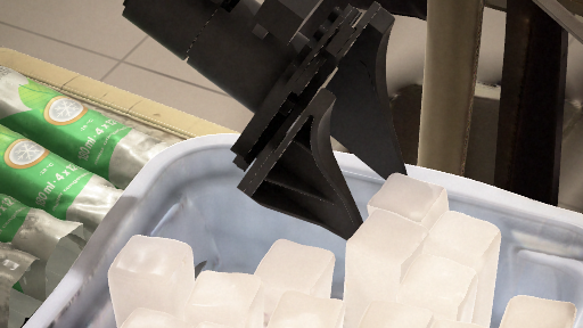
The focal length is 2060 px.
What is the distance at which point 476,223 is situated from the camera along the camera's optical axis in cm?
125.9

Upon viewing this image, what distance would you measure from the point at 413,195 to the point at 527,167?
1.381 meters

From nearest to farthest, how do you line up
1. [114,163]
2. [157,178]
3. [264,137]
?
[264,137]
[157,178]
[114,163]

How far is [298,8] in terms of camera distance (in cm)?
117.4

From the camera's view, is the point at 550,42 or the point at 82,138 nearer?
the point at 82,138

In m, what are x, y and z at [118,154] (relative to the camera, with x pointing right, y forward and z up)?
(-0.123, 1.465, 0.007)

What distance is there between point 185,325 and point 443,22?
119.4 centimetres

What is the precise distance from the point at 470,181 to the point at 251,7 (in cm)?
20.9

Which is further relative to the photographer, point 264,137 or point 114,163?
point 114,163

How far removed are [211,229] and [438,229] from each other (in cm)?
21.6

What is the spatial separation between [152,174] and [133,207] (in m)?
0.034

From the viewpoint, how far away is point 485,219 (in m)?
1.352

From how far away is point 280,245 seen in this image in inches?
49.38

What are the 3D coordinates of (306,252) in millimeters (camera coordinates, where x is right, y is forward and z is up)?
(9, 1251, -54)

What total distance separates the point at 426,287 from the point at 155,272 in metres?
0.160

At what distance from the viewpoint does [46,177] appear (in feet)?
4.756

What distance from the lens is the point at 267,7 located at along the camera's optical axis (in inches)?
46.40

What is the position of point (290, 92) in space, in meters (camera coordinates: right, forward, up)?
(0.000, 1.279, 0.044)

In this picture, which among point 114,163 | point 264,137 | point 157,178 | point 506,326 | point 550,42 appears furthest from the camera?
point 550,42

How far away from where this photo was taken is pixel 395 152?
4.297ft

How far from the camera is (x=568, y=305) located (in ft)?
3.952

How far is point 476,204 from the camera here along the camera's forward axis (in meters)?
1.350

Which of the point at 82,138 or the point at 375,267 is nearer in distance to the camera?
the point at 375,267
